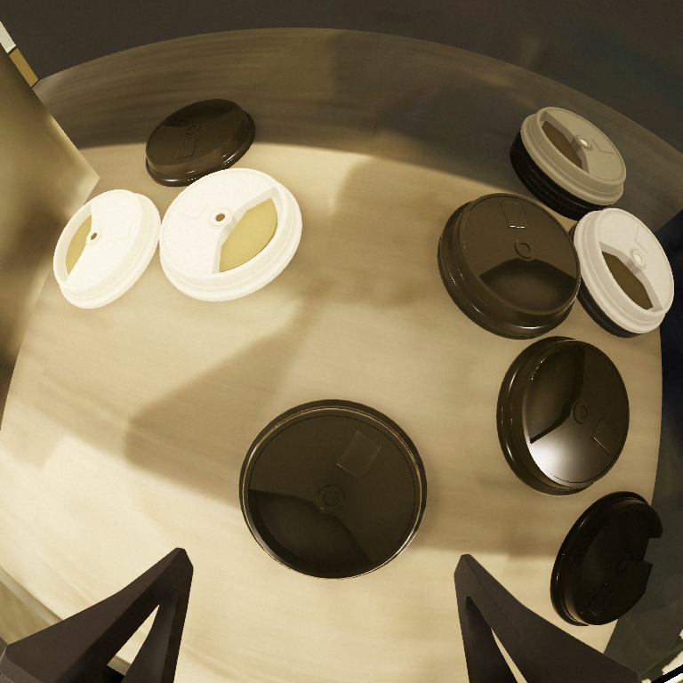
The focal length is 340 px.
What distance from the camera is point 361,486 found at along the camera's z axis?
0.14 meters

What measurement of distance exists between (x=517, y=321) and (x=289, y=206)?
0.14m

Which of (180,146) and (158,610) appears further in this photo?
(180,146)

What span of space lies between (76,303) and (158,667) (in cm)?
21.4

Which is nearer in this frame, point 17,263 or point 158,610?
point 158,610

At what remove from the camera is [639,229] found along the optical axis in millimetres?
168

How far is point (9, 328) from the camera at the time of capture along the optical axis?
16.7 cm

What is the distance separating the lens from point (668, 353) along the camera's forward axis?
16.6 centimetres

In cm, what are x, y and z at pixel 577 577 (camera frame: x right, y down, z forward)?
(12.9, 12.9, 12.4)

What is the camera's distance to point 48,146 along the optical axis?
0.15m

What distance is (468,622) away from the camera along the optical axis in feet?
0.27

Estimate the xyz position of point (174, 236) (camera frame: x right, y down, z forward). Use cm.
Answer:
(-9.9, -6.3, 18.1)

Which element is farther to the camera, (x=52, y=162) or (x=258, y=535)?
(x=52, y=162)

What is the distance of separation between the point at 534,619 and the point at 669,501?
179 millimetres

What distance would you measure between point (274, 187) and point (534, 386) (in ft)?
0.62

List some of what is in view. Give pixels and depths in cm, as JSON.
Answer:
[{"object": "white lid", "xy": [219, 223], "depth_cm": 18.0}, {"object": "black lid", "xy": [569, 416], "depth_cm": 15.0}]

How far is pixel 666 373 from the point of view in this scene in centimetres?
16.5

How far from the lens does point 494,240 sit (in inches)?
6.72
